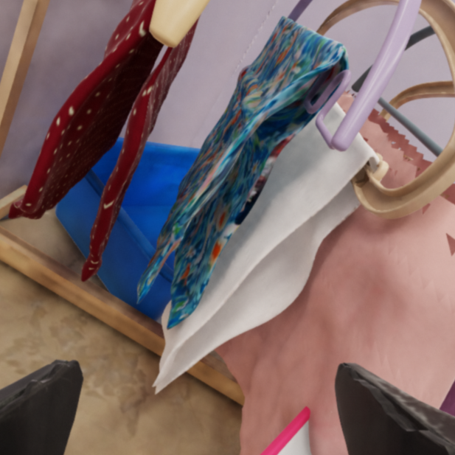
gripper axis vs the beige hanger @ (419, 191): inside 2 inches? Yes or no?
no
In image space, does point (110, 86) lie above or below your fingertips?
above
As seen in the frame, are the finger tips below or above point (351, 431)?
above
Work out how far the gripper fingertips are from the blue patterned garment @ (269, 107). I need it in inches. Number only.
7.1
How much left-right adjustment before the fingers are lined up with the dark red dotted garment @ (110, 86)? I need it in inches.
left: 2.6
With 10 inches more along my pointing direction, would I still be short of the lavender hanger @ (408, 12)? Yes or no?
no
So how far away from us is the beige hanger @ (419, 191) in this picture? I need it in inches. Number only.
8.7
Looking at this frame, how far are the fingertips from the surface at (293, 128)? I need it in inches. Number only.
8.3
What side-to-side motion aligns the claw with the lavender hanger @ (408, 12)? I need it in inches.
right: 3.7
